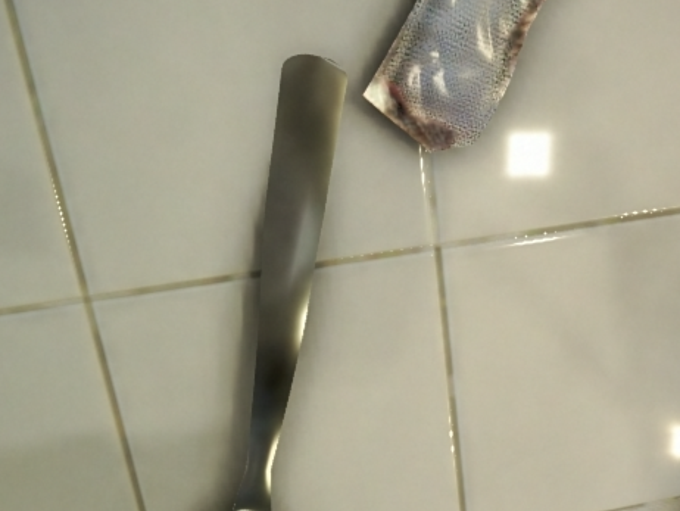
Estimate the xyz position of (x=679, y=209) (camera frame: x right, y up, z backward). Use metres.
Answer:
(0.118, 0.015, -0.213)

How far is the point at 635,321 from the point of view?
21.7 centimetres

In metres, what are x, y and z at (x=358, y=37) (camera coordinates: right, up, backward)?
(0.007, 0.063, -0.196)

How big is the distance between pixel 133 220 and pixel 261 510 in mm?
102

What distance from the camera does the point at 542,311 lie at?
0.21 metres

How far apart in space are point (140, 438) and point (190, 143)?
0.316ft

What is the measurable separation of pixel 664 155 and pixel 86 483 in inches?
8.76

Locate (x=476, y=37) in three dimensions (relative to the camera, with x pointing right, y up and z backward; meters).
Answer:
(0.040, 0.061, -0.188)

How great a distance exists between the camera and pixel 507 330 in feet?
0.70

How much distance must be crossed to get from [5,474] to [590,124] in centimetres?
22.2

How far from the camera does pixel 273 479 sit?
0.699 ft

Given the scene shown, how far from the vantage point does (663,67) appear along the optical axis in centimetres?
20.6

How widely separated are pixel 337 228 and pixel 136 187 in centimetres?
6.2

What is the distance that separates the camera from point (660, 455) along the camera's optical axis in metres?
0.23

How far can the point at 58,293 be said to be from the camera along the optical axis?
0.20 meters

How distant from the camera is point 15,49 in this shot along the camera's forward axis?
189mm

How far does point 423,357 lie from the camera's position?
0.695 feet

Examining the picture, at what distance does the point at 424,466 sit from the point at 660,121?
142mm
